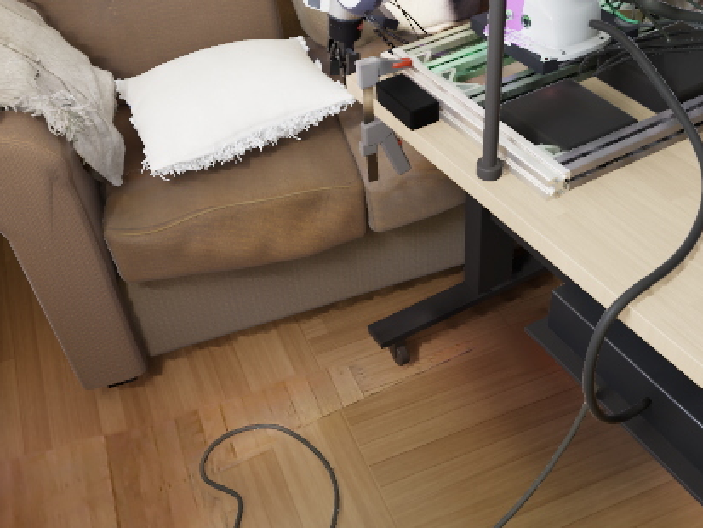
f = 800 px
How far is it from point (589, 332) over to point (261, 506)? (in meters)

Looks like 0.77 m.

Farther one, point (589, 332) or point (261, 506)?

Point (261, 506) is farther.

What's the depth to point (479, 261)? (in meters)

I'd estimate 1.81 m.

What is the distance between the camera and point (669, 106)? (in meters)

Roughly 1.18 m.

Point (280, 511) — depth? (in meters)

Maybe 1.62 m.

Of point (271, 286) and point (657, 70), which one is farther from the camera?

Point (271, 286) lies farther out.

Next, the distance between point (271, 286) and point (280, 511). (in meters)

Roughly 0.51 m.

